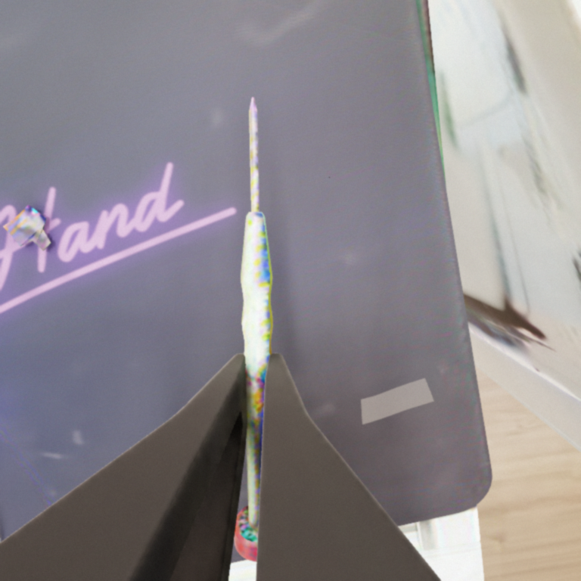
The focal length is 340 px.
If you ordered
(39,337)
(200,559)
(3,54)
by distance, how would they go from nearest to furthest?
1. (200,559)
2. (3,54)
3. (39,337)

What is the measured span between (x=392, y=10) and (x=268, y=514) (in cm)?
15.9

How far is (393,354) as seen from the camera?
0.154 m

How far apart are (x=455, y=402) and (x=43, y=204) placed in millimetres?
200

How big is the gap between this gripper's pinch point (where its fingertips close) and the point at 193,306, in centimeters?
6.5

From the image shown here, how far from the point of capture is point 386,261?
0.145 m

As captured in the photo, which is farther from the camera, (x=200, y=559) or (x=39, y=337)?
(x=39, y=337)

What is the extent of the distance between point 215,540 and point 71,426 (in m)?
0.130

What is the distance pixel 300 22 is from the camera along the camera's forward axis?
12.5cm

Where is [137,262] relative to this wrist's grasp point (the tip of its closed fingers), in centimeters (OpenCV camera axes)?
(-5.7, -3.4, 4.9)

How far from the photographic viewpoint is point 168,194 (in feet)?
0.453

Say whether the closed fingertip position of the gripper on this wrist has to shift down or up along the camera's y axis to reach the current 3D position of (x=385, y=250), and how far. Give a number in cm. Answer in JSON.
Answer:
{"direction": "up", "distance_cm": 4.0}

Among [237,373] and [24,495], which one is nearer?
[237,373]

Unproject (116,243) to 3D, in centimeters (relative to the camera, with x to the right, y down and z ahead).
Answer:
(-7.3, -2.0, 14.2)

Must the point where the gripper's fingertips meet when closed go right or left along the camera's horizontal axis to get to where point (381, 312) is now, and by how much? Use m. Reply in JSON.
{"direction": "right", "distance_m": 0.049}

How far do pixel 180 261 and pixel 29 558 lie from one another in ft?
0.396

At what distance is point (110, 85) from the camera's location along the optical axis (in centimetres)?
12.9

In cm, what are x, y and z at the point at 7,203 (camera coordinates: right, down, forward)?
(-11.6, -3.5, 13.9)

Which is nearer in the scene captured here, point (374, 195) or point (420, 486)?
point (374, 195)

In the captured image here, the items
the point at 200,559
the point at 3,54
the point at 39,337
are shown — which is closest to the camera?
the point at 200,559

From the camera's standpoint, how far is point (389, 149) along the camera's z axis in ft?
0.443

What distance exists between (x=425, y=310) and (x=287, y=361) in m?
0.066

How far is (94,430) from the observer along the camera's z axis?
0.531 ft

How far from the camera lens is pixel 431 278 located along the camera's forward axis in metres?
0.146

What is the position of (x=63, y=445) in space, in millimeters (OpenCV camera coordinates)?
(-110, 75, 164)

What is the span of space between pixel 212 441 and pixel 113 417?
0.431ft

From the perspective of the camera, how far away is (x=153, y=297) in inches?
5.81
